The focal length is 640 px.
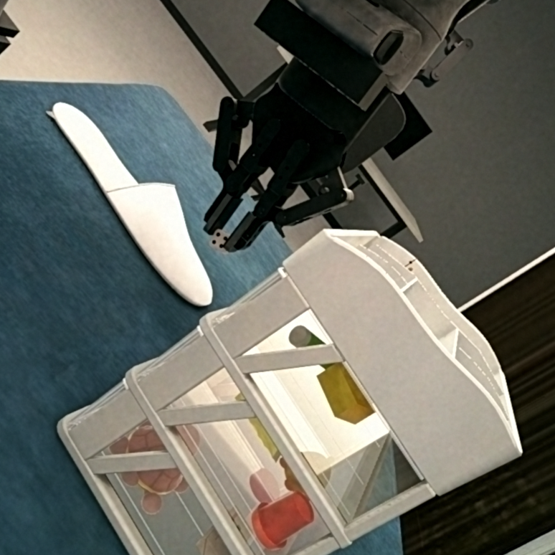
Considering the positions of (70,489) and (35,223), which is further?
(35,223)

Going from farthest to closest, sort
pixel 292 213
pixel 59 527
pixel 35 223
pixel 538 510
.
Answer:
pixel 538 510 → pixel 35 223 → pixel 292 213 → pixel 59 527

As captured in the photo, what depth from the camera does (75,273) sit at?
542 mm

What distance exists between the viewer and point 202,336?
378 millimetres

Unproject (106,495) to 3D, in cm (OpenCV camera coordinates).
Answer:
(-10.9, 13.8, 40.6)

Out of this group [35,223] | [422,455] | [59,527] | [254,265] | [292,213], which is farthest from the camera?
[254,265]

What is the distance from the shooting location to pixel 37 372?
431mm

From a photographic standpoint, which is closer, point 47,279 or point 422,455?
point 422,455

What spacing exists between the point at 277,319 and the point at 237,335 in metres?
0.03

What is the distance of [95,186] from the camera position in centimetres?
67.4

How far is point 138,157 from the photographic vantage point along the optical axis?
0.83 m

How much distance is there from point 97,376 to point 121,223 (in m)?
0.23

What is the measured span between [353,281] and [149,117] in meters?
0.70

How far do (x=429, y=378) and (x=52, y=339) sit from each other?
0.900ft

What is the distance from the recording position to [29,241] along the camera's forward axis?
514 mm

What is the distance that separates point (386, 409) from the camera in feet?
1.15

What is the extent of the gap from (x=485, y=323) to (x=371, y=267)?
1.06m

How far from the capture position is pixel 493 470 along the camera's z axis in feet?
4.13

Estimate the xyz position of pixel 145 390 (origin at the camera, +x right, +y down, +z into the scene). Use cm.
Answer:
(-8.1, 6.9, 39.1)

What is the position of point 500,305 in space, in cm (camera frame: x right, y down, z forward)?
(46.0, 5.7, 132.7)

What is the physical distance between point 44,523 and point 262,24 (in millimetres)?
334

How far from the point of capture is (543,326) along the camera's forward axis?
4.194ft

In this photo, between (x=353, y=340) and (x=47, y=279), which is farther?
(x=47, y=279)
